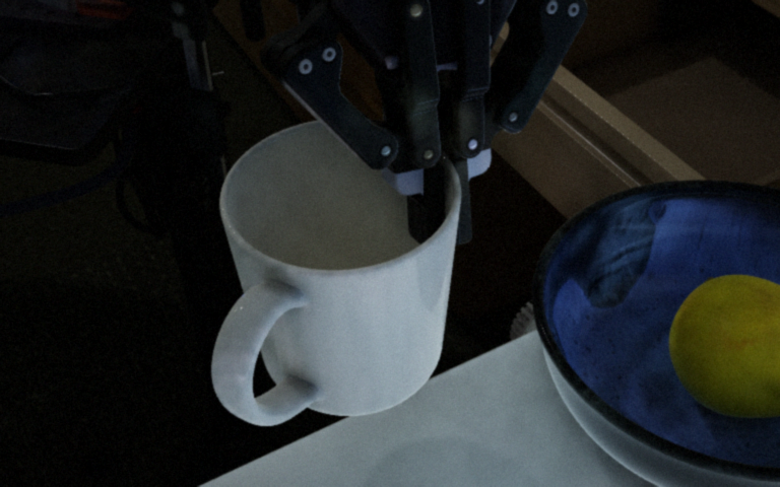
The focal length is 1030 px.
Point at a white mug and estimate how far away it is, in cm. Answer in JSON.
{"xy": [330, 225], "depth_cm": 46.1}
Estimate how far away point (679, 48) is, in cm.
112.5
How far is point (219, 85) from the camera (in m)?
2.11
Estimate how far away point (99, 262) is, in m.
1.71
